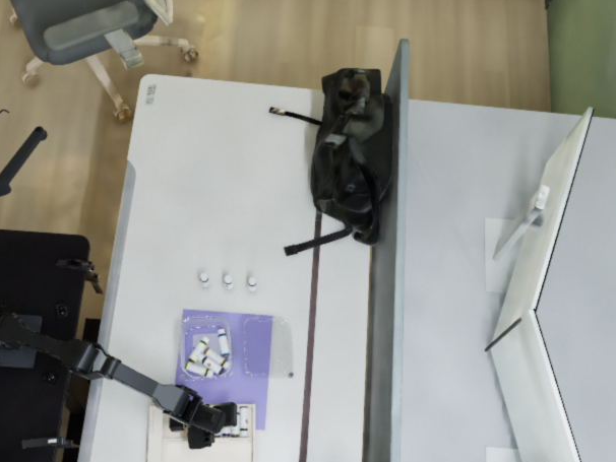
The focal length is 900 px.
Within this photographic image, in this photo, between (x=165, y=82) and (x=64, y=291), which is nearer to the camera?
(x=64, y=291)

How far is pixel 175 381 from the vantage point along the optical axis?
2.540 m

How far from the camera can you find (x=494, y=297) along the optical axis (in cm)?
269.7

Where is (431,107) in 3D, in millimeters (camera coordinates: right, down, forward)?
(403, -405, 2917)

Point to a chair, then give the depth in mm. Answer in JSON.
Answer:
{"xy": [83, 18], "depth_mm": 2977}

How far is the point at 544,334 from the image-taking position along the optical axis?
2666mm

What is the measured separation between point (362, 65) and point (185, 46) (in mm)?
746

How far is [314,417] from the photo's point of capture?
8.311 ft

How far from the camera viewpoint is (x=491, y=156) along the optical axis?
2.867 m

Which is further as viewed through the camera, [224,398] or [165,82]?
[165,82]

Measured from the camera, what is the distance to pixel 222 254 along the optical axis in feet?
8.809

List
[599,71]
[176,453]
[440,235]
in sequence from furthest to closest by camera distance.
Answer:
1. [599,71]
2. [440,235]
3. [176,453]

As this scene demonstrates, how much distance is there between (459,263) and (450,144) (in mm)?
401

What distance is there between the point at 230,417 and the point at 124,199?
0.765 m

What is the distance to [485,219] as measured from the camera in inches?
109.49

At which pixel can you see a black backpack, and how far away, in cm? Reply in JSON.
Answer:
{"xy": [347, 138], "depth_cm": 245.2}

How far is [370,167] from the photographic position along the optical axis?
7.930 feet

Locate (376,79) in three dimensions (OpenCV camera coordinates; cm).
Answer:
(19.8, -43.7, 257.9)

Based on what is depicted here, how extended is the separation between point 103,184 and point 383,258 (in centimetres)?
143.4
